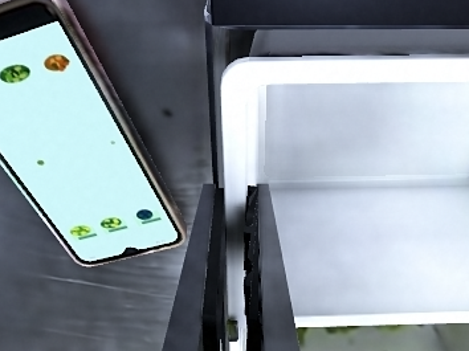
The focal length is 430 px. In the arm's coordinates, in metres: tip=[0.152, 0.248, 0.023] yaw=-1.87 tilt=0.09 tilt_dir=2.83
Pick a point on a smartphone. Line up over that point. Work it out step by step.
Smartphone: at (76, 156)
Where the gripper would land: (239, 83)
Gap right in the image ≈ -0.087 m
Gap up in the image ≈ -0.040 m
Image right, in the arm's axes = (cos(yaw), sin(yaw)) = (cos(-1.87), sin(-1.87)) = (-0.295, -0.956)
Image up, in the arm's axes = (-sin(yaw), cos(yaw)) = (0.956, -0.295)
Move = gap right * image right + gap up * image up = -0.087 * (-0.295, -0.956) + (-0.040) * (0.956, -0.295) = (-0.013, 0.095) m
Target = tip + move = (0.152, 0.248) + (-0.013, 0.095) = (0.139, 0.343) m
Distance to move = sqrt((-0.013)^2 + 0.095^2) = 0.096 m
Lined up before moving (within 0.02 m)? 0.096 >= 0.02, so no
